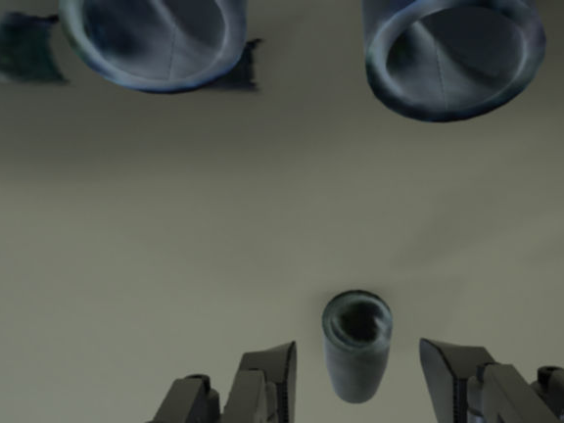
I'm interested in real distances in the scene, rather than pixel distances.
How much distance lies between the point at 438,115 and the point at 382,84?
11 millimetres

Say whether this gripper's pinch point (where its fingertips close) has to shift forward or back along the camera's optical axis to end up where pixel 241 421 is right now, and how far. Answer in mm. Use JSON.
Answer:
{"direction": "back", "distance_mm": 104}

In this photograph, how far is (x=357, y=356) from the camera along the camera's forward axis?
240mm

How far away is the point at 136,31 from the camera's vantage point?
0.105 metres

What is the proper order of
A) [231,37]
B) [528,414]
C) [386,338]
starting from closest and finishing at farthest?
1. [231,37]
2. [528,414]
3. [386,338]

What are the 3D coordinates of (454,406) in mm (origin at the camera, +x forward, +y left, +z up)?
(172, -41, -46)

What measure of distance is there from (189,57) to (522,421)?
0.081 m

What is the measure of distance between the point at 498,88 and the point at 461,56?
0.010 meters

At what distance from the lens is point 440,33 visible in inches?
4.50

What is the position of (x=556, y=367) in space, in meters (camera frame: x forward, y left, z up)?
(0.161, -0.060, -0.034)

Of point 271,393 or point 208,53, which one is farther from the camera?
point 271,393

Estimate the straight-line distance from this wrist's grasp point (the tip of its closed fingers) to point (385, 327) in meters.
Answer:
0.015

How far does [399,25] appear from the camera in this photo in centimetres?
9.3

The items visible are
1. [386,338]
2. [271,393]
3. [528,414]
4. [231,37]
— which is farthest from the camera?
[386,338]

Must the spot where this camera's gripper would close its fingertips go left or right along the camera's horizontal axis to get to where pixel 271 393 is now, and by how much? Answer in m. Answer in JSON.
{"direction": "left", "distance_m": 0.026}

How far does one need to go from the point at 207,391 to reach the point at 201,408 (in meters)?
0.012

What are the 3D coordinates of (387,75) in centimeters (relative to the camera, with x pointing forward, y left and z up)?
(10.1, -1.5, 1.9)

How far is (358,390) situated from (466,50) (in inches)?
7.05

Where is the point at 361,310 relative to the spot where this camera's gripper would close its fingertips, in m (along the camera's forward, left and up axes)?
(0.025, -0.004, 0.009)

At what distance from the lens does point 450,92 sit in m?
0.107

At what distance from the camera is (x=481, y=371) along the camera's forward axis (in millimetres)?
163

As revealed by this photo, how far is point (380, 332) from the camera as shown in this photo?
0.845 ft

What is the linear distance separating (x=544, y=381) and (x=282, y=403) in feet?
0.196

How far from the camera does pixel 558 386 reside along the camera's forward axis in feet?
0.477

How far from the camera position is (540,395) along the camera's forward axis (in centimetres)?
15.6

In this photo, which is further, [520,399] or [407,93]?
[520,399]

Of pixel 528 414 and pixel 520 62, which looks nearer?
pixel 520 62
